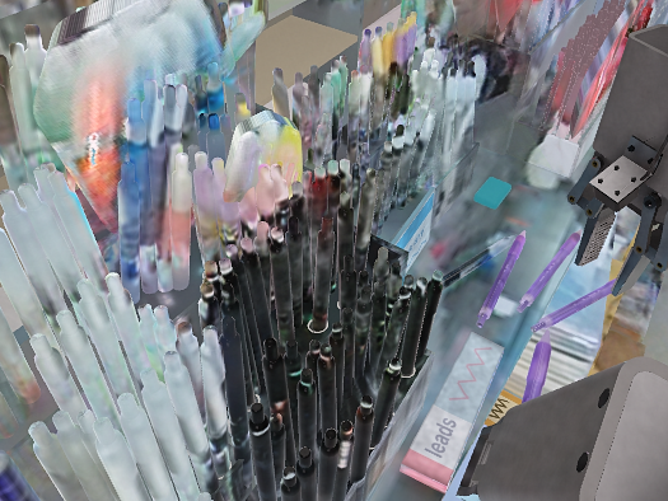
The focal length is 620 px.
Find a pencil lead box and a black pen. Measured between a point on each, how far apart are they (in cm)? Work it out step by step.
Pencil lead box: at (434, 438), depth ~ 46.1 cm
Black pen: at (392, 380), depth ~ 33.6 cm
Difference across the image ~ 7.8 cm
Depth difference = 46.1 - 33.6 = 12.5 cm
Distance = sqrt(difference across the image**2 + depth difference**2) = sqrt(7.8**2 + 12.5**2) = 14.7 cm
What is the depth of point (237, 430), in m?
0.33
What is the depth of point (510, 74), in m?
0.69
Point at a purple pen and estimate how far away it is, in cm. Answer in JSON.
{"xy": [537, 369], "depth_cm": 38.8}
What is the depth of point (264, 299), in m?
0.35
